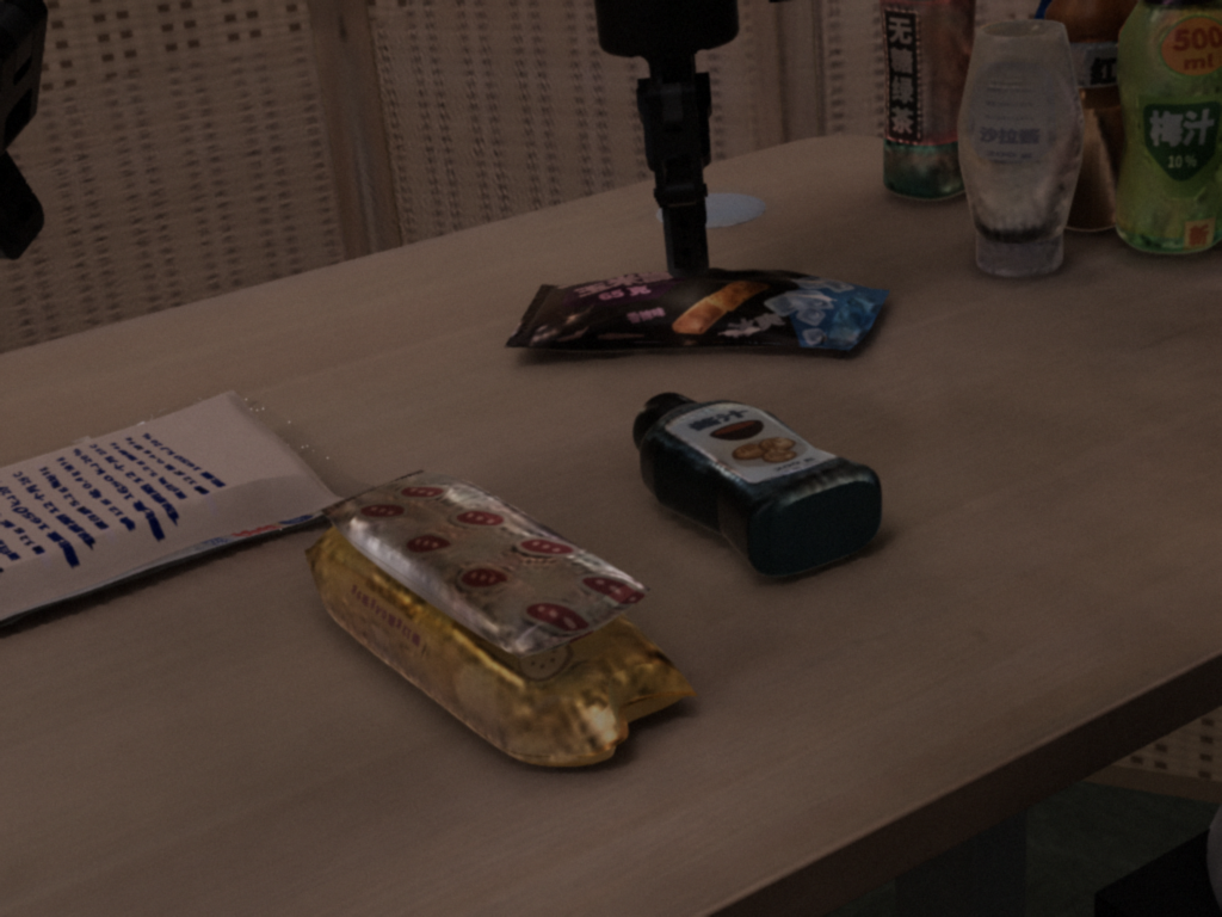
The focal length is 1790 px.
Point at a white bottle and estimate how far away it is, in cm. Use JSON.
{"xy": [1031, 99], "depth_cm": 100.7}
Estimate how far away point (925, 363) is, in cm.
94.8
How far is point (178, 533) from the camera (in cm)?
79.8
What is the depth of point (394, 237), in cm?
188.9
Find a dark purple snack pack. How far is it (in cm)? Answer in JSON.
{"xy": [610, 312], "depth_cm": 99.2}
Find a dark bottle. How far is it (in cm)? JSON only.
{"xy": [745, 467], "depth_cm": 75.9}
